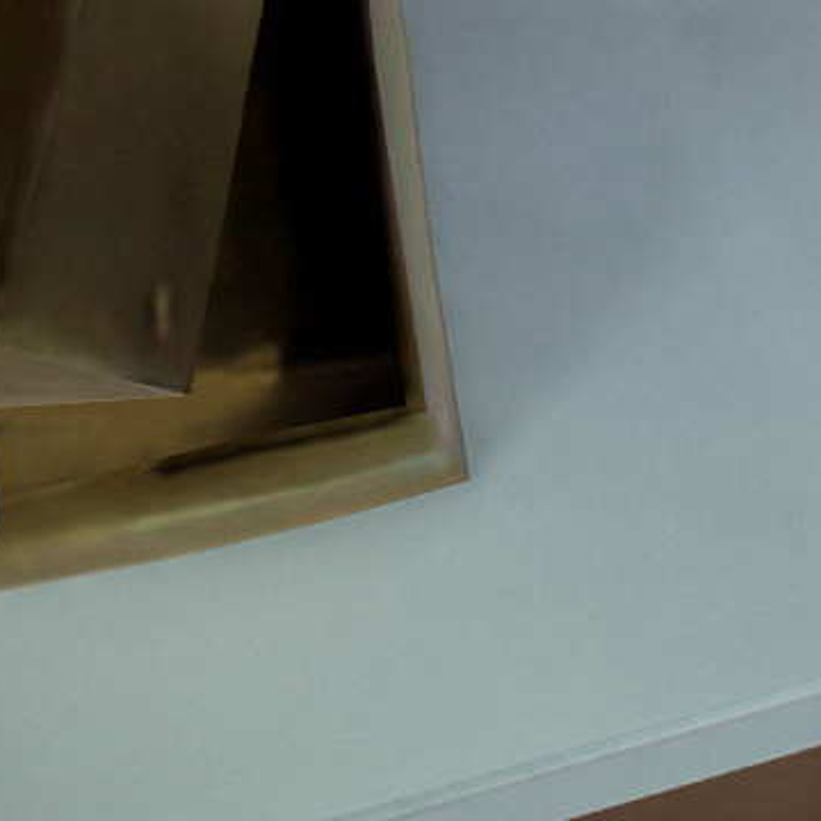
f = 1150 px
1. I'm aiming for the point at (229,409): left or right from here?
left
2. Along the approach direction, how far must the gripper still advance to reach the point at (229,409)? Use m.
0.288 m
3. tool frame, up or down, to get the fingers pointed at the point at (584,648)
down
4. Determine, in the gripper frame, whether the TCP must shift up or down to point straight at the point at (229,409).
down
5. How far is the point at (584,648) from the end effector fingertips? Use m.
0.305 m
